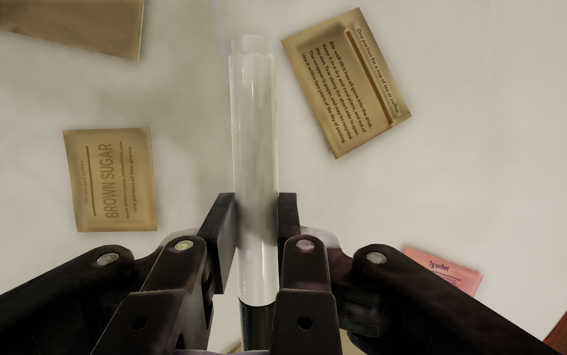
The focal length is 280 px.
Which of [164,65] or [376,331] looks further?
[164,65]

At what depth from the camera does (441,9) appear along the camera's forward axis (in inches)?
5.91

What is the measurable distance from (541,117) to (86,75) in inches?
10.25

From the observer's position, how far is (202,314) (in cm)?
7.4

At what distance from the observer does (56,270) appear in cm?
6.9

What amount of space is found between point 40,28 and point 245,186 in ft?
0.470

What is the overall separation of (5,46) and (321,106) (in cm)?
17.3

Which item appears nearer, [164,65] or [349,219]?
[164,65]

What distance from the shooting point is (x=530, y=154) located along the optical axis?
0.172 meters

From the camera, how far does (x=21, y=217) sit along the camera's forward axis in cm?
17.8

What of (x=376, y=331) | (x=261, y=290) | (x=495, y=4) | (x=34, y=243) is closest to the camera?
(x=376, y=331)

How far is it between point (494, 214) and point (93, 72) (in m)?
0.254

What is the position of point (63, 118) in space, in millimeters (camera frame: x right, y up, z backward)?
(-126, 33, -163)

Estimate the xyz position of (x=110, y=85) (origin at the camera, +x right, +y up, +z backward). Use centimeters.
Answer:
(-9.6, 5.1, -15.8)

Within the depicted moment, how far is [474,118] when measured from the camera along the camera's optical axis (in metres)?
0.166

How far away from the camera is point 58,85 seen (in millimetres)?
158

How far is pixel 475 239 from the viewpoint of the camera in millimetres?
187
